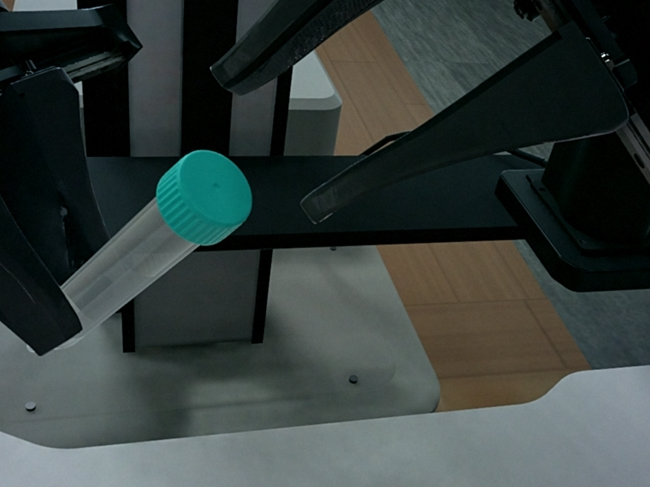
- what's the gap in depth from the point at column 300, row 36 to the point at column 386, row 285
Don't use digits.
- seventy-four centimetres
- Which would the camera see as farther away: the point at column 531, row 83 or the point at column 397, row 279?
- the point at column 397, row 279
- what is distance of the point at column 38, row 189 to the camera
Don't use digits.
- twenty-four centimetres
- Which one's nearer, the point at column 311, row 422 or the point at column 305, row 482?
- the point at column 305, row 482
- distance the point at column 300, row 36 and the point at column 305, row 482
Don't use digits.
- thirty-three centimetres
